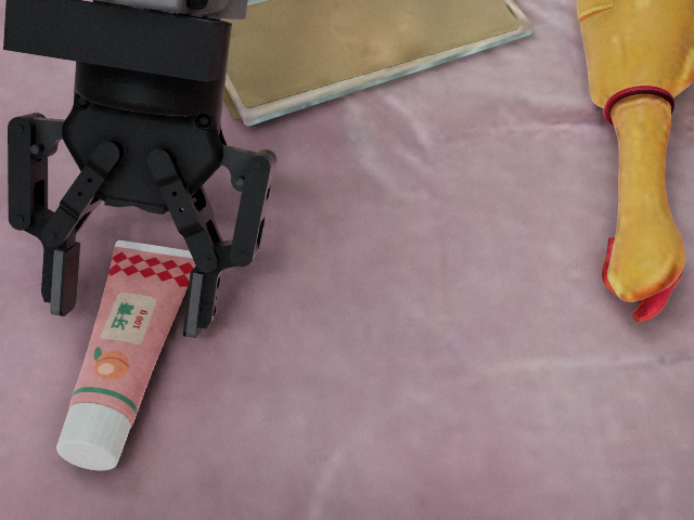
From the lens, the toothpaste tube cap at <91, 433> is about 474 mm away.
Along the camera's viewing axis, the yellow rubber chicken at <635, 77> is 601 mm out.
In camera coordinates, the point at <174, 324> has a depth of 545 mm.
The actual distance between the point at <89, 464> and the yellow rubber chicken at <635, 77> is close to 398 mm.
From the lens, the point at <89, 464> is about 489 mm away.
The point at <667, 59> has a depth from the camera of 600 mm.
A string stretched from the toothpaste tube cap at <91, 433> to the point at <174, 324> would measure 91 mm.
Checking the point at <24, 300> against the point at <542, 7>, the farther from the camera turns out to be the point at <542, 7>.
